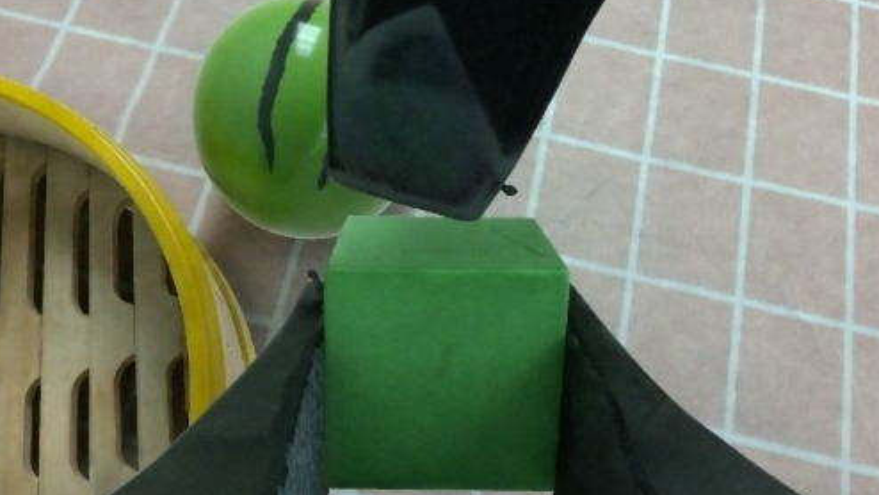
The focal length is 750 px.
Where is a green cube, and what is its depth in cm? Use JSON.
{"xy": [475, 348], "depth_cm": 10.7}
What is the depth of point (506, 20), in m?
0.09
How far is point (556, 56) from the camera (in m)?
0.09
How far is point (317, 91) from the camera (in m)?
0.21
